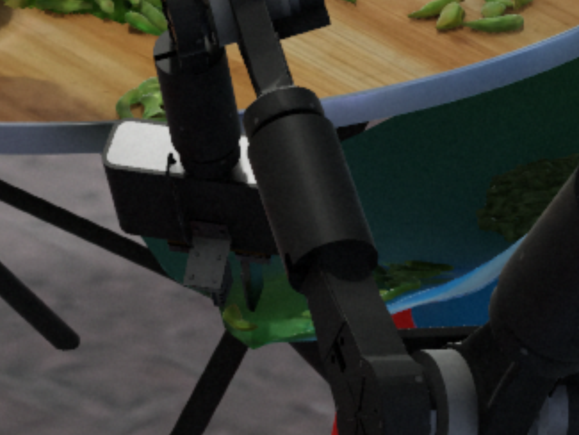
Between point [505, 120] and point [478, 341], the more distant from the lens is point [505, 120].
Seen from the camera, point [494, 236] lies at a depth of 13.2 ft.
Point [414, 359] appears at a camera distance of 11.2 ft.
Point [298, 321] is at a depth of 12.4 ft.
